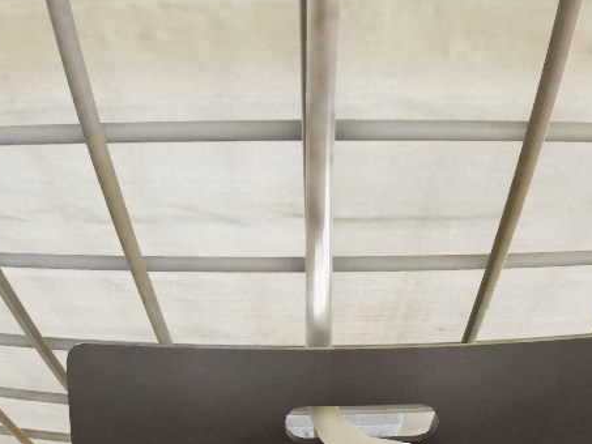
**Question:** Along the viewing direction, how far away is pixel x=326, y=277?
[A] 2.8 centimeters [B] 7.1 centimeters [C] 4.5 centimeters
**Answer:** B

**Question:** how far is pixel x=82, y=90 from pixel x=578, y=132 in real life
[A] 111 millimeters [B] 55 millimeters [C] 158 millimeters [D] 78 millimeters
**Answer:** B

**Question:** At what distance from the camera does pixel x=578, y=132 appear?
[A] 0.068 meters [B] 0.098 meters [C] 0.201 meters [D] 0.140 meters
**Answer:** A

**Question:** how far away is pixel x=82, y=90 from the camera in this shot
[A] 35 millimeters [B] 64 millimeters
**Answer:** B

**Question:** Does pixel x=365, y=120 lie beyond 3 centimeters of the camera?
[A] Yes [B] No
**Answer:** A

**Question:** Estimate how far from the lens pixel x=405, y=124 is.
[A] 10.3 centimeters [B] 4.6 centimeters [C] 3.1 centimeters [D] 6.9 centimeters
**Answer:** D

